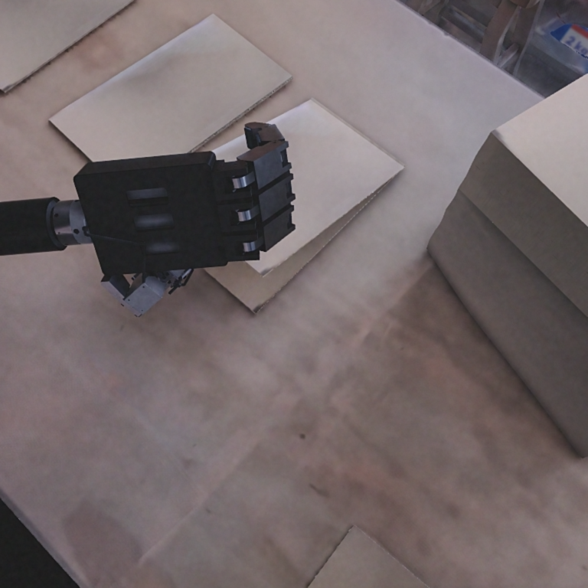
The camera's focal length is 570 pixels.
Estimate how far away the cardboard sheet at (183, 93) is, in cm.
87.3
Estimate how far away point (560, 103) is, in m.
0.531
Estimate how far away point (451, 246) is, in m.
0.703
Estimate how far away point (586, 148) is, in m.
0.511
